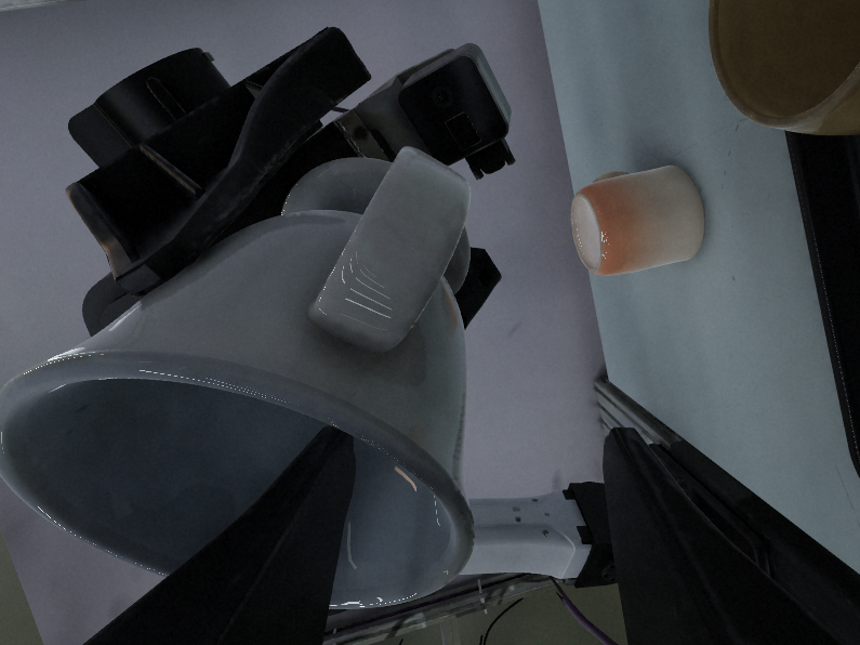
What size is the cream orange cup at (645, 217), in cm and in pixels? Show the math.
Physical size ≈ 11.8 cm
Edges: (571, 230), (704, 208)
Size in pixels = sqrt((704 - 571)^2 + (230 - 208)^2) = 135 px
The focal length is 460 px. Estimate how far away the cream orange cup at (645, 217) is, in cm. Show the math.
Distance from the camera = focal length * physical size / size in pixels = 460 * 11.8 / 135 = 40.2 cm
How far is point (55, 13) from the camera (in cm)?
62.6
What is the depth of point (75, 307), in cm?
66.3
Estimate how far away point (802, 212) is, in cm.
25.1
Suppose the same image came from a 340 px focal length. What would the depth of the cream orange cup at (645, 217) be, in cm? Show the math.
Distance from the camera = focal length * physical size / size in pixels = 340 * 11.8 / 135 = 29.7 cm
